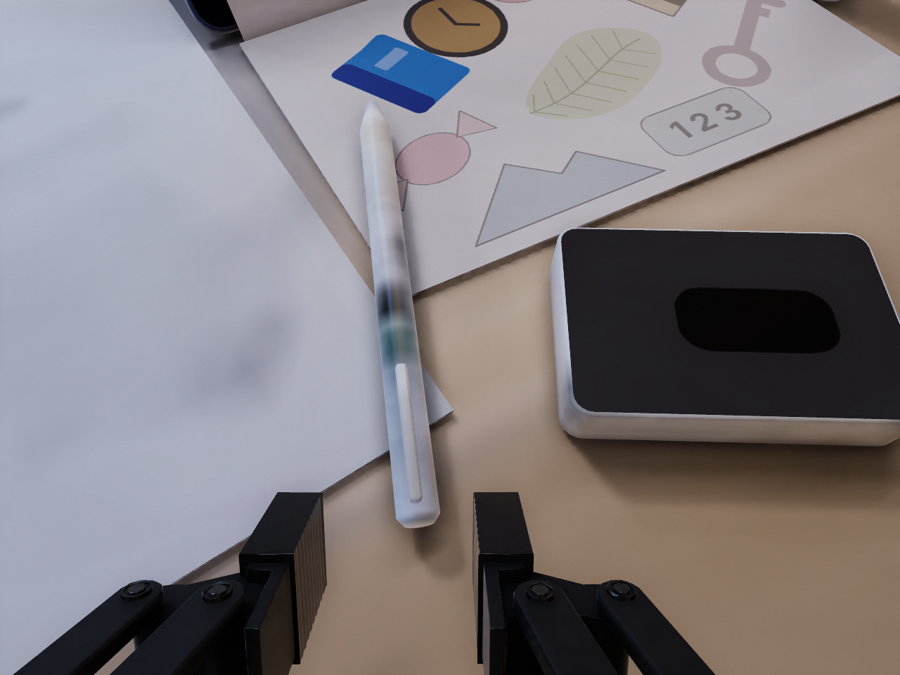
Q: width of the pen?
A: 1.0 centimetres.
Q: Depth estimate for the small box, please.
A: 14.9 centimetres.
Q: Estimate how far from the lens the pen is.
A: 18.2 centimetres.
